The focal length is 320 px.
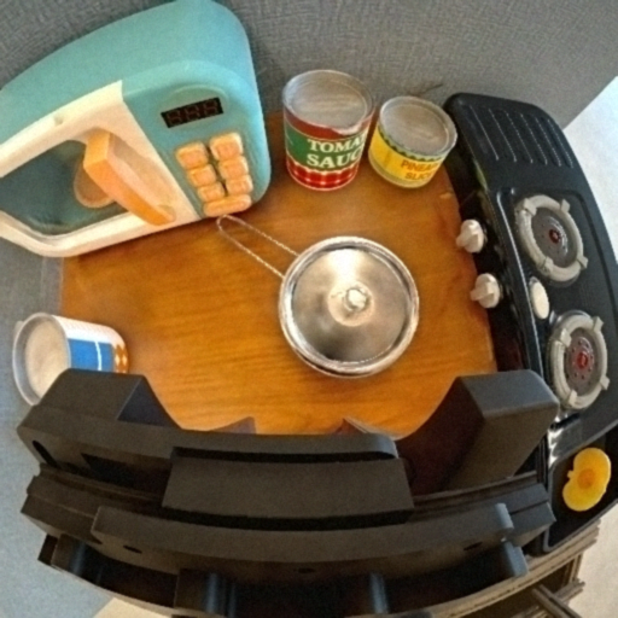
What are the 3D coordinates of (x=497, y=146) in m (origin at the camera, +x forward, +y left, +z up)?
(0.229, -0.175, 0.151)

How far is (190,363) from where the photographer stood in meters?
0.235

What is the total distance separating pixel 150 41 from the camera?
11.1 cm

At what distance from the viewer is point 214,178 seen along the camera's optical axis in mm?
189

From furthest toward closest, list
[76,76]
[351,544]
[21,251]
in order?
[21,251] > [76,76] > [351,544]

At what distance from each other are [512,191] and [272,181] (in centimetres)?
21.4

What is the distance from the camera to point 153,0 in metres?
0.125

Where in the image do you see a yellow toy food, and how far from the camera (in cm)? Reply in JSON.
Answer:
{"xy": [592, 468], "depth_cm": 18.5}

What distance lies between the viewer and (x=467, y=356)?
9.46 inches

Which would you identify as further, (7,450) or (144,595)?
(7,450)

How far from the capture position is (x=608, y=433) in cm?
21.5

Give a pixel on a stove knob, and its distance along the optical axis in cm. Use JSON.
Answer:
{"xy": [490, 298], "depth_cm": 22.4}

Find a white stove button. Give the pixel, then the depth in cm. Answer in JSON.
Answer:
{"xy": [536, 290], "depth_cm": 20.5}

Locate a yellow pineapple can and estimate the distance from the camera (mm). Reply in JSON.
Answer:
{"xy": [412, 149], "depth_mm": 210}

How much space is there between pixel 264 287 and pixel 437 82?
0.927ft

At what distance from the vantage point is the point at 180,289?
24.5cm

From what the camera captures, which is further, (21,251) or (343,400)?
(21,251)

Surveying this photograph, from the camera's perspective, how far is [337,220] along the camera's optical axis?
10.11 inches

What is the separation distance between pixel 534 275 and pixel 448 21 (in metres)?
0.236

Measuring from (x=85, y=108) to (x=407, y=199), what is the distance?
25.3 centimetres

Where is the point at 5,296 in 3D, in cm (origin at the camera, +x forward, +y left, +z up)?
(22.9, 32.9, 1.4)

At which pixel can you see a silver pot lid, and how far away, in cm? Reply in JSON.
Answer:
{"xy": [355, 301], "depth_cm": 20.0}
